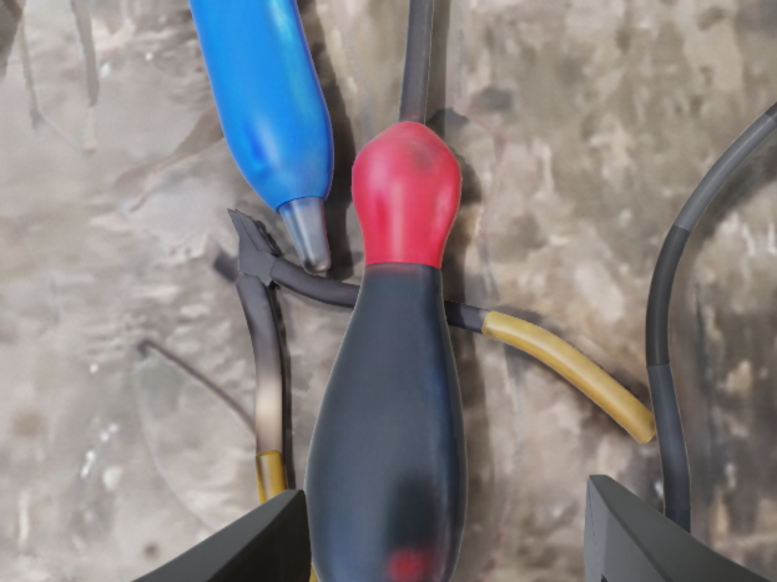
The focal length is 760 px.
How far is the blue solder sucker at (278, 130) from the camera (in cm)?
18.6
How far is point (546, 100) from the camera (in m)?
0.205
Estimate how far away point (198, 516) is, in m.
0.185
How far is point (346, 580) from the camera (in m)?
0.151
